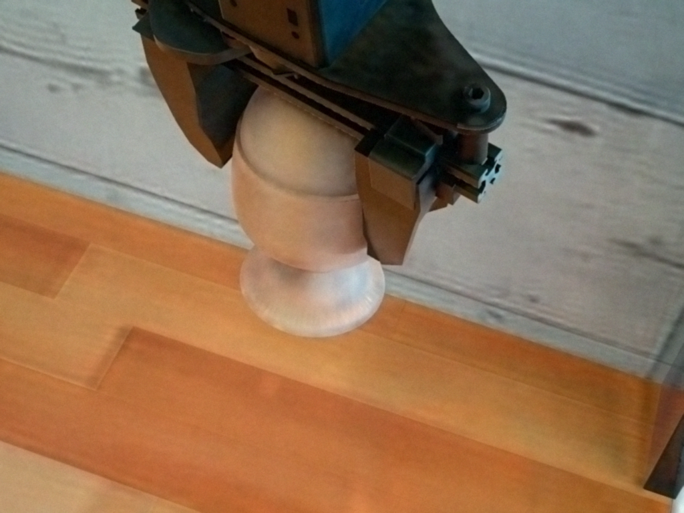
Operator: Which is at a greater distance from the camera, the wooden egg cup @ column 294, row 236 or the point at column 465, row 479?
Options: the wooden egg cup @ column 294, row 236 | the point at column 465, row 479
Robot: the point at column 465, row 479
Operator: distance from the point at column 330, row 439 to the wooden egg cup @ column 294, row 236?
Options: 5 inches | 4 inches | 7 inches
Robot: 5 inches
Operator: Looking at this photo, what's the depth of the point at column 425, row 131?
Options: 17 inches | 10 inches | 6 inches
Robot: 10 inches
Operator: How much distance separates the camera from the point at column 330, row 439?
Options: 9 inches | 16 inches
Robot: 16 inches
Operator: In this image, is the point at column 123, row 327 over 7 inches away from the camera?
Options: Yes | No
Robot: Yes
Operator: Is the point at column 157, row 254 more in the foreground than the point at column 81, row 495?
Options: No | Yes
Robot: No
